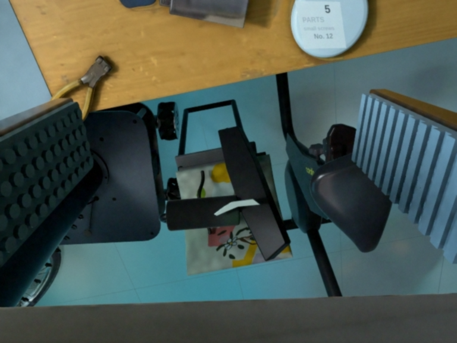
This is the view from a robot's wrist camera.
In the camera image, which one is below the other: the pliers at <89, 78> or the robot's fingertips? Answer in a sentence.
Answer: In the camera image, the robot's fingertips are below the pliers at <89, 78>.
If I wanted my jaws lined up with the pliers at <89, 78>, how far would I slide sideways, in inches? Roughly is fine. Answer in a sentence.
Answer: Lining my fingers up with the pliers at <89, 78> takes a sideways move of 6 in left.
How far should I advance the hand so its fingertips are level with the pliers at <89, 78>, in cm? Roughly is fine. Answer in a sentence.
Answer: The remaining forward travel before the fingers are even with the pliers at <89, 78> is 28 cm.
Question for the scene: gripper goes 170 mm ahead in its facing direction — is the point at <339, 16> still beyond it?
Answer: Yes.
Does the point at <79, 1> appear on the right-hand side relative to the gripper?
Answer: No.
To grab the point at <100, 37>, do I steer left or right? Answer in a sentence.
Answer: Relative to the gripper, the point at <100, 37> is on the left.
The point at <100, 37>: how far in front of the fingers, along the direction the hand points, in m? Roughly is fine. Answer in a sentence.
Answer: Moving straight along its axis, the tool tip reaches the level of the point at <100, 37> after 0.29 m.
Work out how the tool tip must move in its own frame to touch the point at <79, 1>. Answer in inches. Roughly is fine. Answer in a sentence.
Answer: The TCP reaches the point at <79, 1> after a tool-frame translation of 6 in left, 2 in up and 11 in forward.
